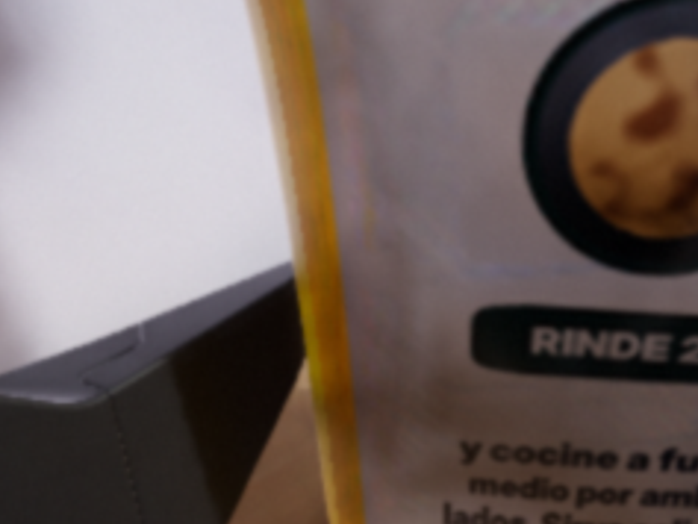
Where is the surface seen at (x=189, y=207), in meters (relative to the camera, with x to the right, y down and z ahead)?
(-0.062, -0.024, 0.268)

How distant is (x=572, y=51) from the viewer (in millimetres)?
46

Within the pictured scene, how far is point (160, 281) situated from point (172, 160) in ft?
0.172

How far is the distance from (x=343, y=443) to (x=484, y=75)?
0.052m

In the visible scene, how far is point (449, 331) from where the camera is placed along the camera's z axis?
65mm

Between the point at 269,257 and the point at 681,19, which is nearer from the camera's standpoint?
the point at 681,19

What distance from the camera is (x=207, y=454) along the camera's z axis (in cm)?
8.8

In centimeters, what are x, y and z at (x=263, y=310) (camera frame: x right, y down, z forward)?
(-1.1, 0.7, 9.6)

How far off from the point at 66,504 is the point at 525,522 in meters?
0.051

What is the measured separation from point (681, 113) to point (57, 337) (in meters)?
0.259

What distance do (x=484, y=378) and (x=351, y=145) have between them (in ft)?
0.098

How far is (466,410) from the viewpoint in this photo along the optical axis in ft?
0.230

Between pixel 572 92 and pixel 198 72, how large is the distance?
220 millimetres

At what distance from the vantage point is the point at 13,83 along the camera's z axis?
8.57 inches

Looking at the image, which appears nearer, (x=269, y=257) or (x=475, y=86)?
(x=475, y=86)

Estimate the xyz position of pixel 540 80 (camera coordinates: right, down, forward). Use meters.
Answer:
(0.016, -0.015, 0.048)

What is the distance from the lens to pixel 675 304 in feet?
0.184

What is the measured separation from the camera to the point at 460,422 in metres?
0.071

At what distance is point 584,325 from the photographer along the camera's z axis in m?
0.060

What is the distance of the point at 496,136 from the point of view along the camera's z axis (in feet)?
0.169
